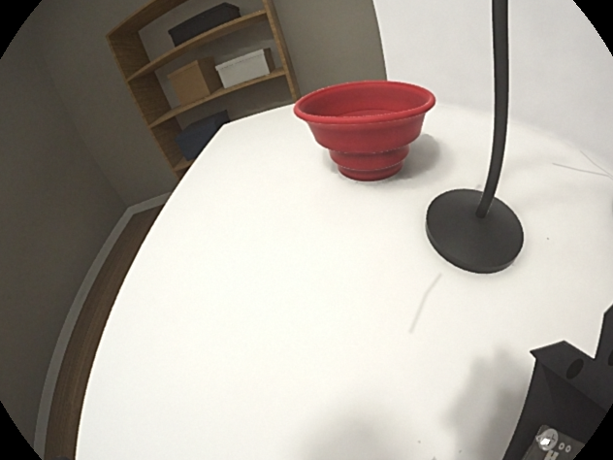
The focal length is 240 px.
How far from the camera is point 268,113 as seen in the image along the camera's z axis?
506mm

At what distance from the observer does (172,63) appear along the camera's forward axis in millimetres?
1173

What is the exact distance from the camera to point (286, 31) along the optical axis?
1.098m

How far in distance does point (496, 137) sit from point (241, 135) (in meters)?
0.430

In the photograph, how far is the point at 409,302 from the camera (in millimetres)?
137

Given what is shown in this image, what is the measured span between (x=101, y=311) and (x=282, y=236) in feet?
6.108

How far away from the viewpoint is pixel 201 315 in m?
0.167

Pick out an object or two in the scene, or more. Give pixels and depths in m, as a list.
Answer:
- red ribbed cup [358, 135]: 0.174 m
- box [204, 75]: 1.046 m

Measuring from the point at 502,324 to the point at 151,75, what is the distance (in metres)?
1.900

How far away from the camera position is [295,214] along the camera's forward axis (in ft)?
0.730

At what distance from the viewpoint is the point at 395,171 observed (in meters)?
0.222

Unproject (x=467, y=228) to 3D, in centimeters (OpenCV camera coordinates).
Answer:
(11.3, -0.1, 14.4)

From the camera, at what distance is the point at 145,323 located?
0.564 feet

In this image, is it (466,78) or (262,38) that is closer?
(466,78)

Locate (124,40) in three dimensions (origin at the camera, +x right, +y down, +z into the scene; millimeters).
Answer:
(-1110, -1155, 846)

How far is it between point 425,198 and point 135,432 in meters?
0.306

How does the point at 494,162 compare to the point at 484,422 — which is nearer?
the point at 484,422

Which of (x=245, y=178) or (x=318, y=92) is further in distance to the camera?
(x=245, y=178)
